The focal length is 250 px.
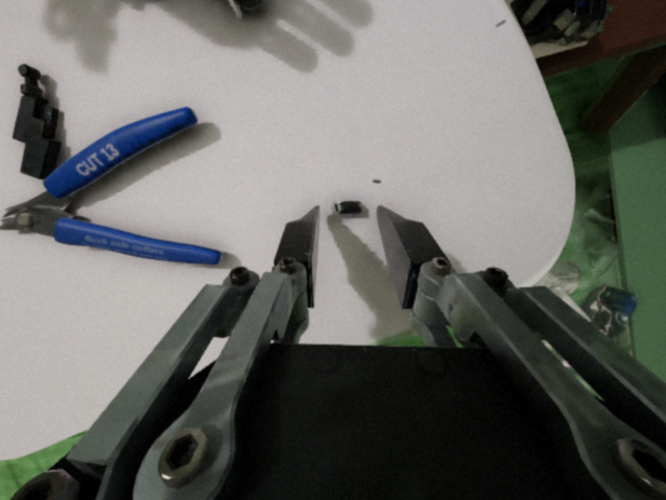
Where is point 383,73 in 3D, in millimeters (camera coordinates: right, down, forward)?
(26, -94, 125)

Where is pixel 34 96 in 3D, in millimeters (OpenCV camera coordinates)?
(-159, -82, 118)

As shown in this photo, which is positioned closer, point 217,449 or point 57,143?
point 217,449

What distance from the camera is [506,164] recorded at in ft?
0.448

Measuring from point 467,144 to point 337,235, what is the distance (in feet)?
0.284

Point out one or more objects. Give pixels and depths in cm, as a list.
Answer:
- blue side cutters [43,220]: 13.2 cm

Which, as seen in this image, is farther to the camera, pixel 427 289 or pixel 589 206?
pixel 589 206

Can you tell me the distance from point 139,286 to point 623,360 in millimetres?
194

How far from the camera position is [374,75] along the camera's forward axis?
0.411 feet

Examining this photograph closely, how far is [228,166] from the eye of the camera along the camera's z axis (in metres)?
0.134

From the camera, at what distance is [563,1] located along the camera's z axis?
181 millimetres

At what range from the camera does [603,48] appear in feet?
0.697

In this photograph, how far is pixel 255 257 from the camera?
0.145 metres

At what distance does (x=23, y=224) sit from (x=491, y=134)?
263 millimetres

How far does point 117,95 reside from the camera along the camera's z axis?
12.5 cm

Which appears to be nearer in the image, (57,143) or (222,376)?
(222,376)

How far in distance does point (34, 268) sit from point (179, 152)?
0.116 m

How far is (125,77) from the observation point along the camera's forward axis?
0.403ft
